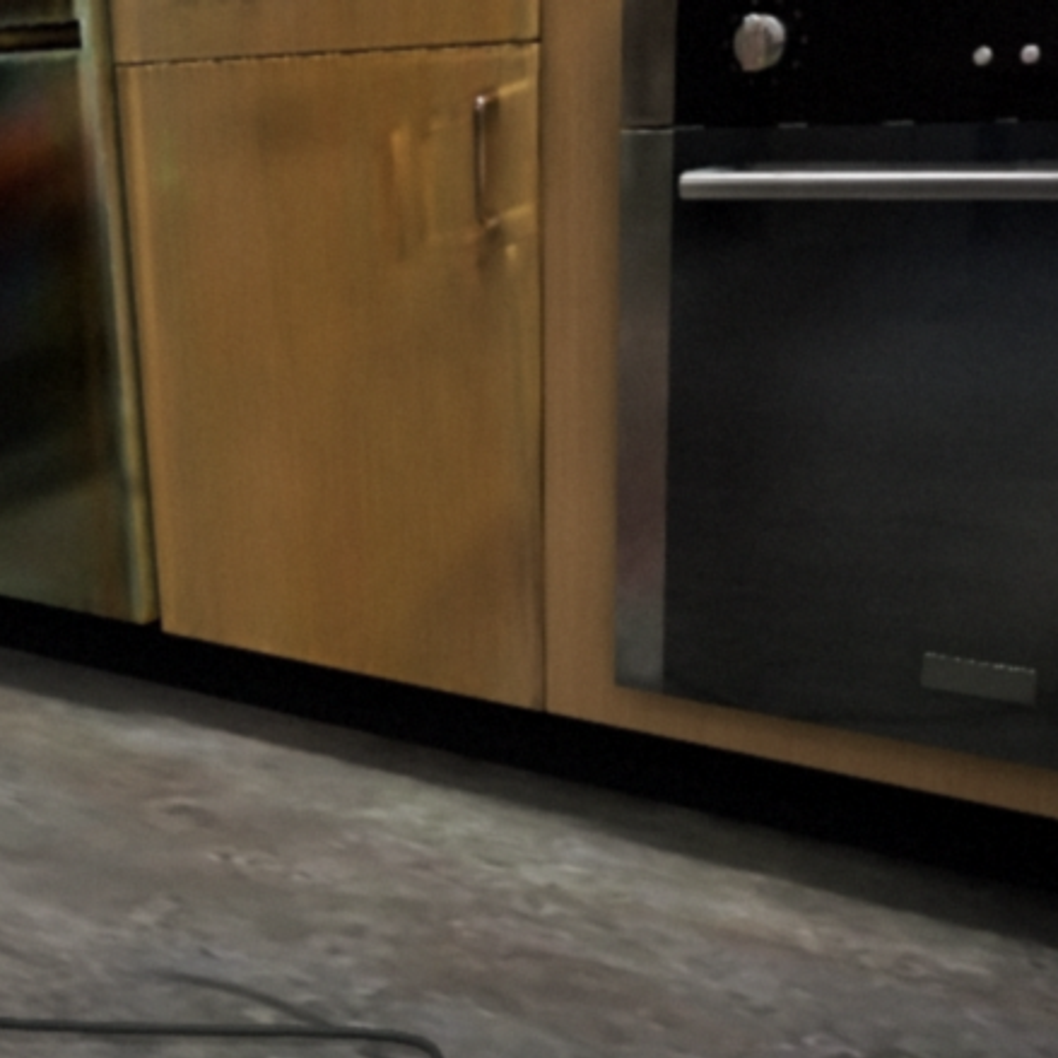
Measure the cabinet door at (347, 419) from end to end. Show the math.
Physical size ≈ 58.0 cm
Edge pixels: (327, 55), (362, 674)
Size in the image = √((362 - 327)² + (674 - 55)²) = 620 px
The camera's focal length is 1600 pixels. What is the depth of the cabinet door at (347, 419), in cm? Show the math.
Depth = focal length · physical size / size in the image = 1600 · 58.0 / 620 = 149.7 cm
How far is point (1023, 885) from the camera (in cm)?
133.0
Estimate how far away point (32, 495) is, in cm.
175.6
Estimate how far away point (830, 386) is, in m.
1.200
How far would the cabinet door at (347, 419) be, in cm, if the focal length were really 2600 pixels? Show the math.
Depth = focal length · physical size / size in the image = 2600 · 58.0 / 620 = 243.2 cm
